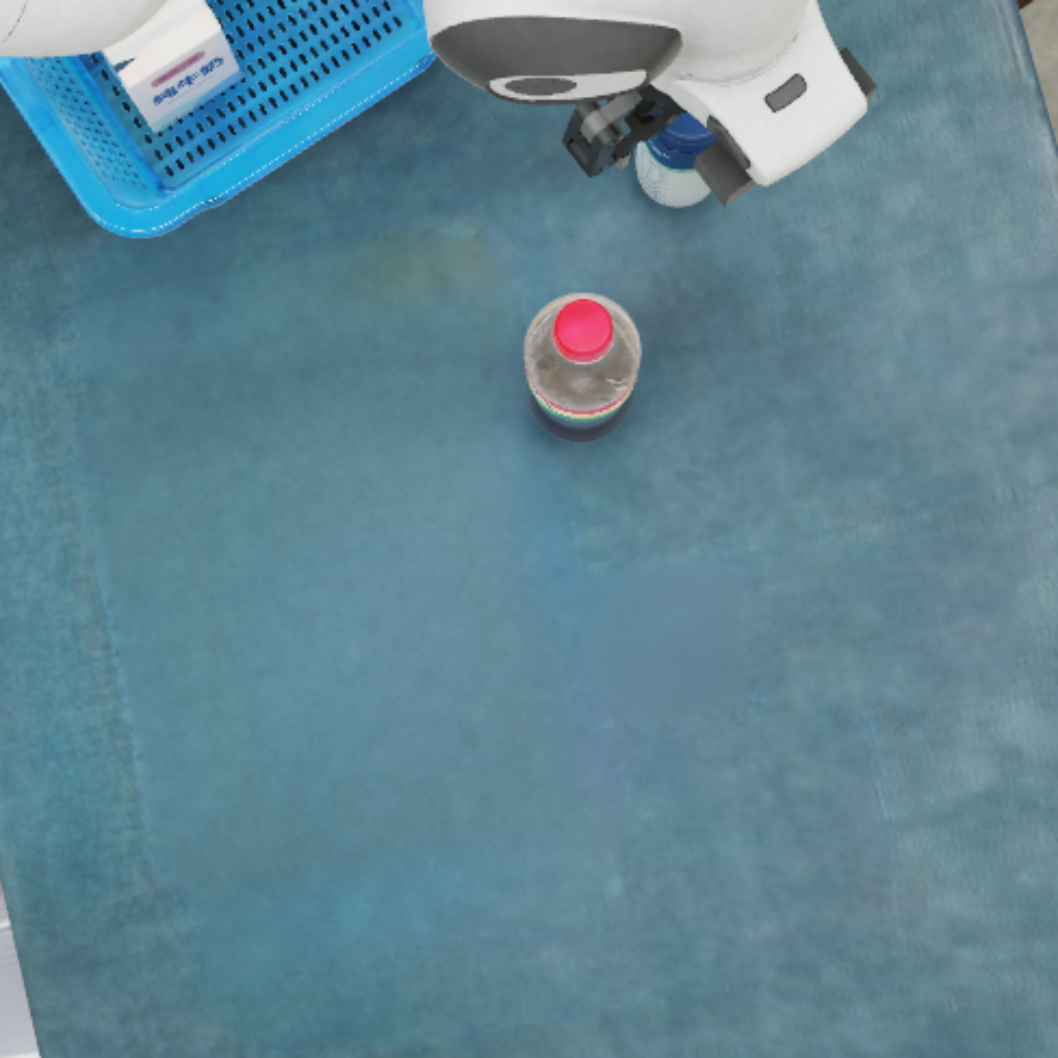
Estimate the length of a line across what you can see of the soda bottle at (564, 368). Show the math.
Physical span ≈ 6.0 cm
Endpoints: (524, 368), (636, 368)
Span in the image = 636 - 524 = 112 px
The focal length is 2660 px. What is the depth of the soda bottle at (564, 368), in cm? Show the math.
Depth = focal length × physical span / span in the image = 2660 × 6.0 / 112 = 142.5 cm
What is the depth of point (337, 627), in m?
1.576
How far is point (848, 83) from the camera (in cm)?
125.3
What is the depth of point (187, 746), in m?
1.569
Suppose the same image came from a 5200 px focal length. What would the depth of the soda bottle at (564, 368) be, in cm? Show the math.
Depth = focal length × physical span / span in the image = 5200 × 6.0 / 112 = 278.6 cm
